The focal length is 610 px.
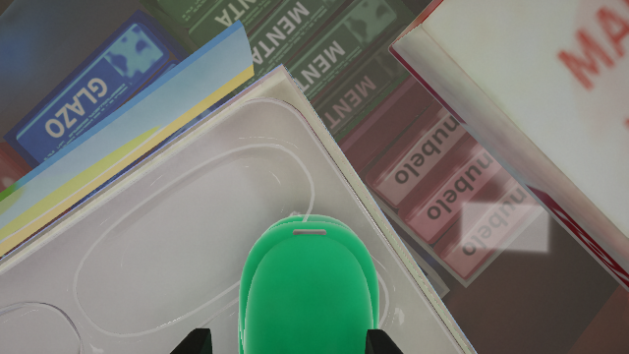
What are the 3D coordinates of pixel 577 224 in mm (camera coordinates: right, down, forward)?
(54, 10, 127)

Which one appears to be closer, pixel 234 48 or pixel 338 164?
pixel 234 48

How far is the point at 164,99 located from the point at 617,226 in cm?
7.5

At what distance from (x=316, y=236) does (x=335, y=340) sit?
0.021m

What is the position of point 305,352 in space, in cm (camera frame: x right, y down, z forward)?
(-0.2, 3.3, 11.7)

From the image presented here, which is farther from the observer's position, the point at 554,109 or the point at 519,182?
the point at 519,182

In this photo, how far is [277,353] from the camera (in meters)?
0.117

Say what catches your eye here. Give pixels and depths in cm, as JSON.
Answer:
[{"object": "colourful cardboard display box", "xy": [16, 208], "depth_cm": 7.4}]

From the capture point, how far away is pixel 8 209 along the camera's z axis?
7.1cm

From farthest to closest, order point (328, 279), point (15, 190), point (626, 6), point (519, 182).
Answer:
point (519, 182) > point (328, 279) > point (626, 6) > point (15, 190)

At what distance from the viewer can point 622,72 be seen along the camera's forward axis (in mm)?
97

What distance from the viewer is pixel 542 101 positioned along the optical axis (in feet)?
0.321

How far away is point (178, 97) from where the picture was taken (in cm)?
7.5

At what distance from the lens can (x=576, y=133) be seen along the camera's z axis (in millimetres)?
98

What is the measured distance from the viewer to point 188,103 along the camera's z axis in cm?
8.6

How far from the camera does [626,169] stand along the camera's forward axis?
99 mm

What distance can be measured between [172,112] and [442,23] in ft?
0.145
